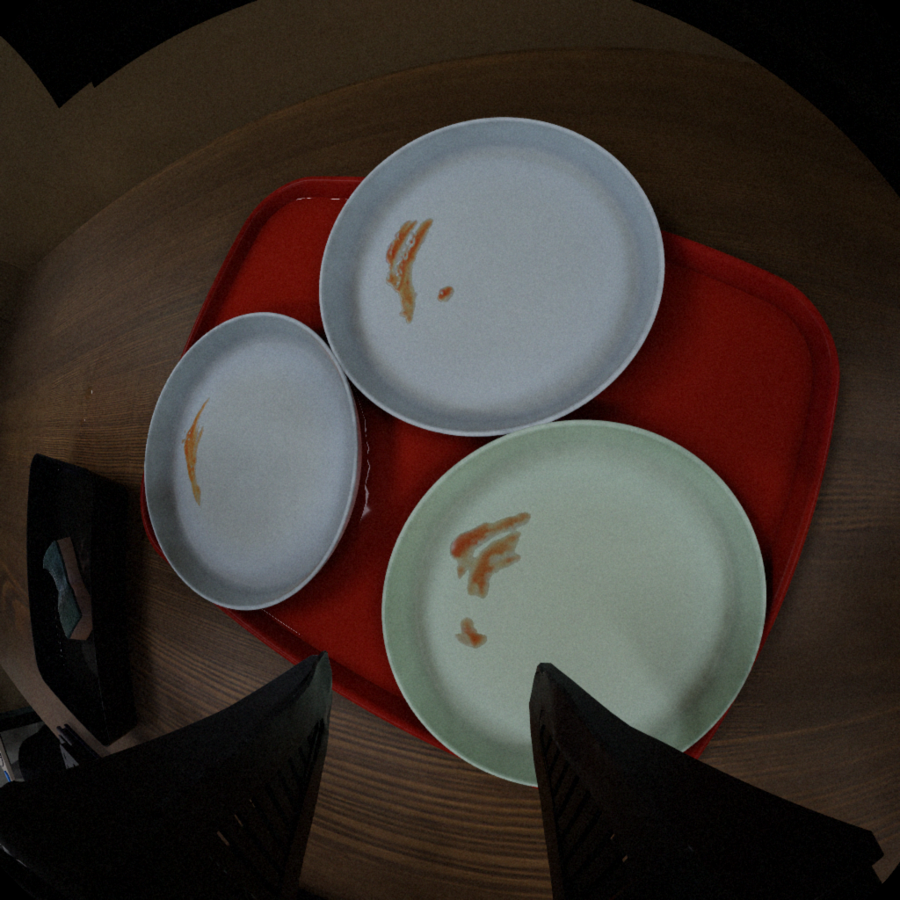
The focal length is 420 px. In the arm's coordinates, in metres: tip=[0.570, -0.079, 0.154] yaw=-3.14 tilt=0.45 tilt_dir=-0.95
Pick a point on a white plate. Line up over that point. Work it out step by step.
White plate: at (286, 453)
Where the gripper would land: (502, 586)
Error right in the image ≈ -0.130 m
Error up in the image ≈ 0.063 m
Image right, in the arm's axes = (cos(yaw), sin(yaw)) = (cos(-3.14), sin(-3.14)) = (-1.000, -0.002)
Image up, in the arm's axes = (-sin(yaw), cos(yaw)) = (0.002, -1.000)
Move = error right * image right + error up * image up = -0.130 * (-1.000, -0.002) + 0.063 * (0.002, -1.000) = (0.130, -0.063) m
Target = tip + move = (0.570, -0.079) + (0.130, -0.063) = (0.700, -0.142) m
Length of the move = sqrt(0.130^2 + (-0.063)^2) = 0.144 m
Already lined up (within 0.02 m)? 0.144 >= 0.02, so no
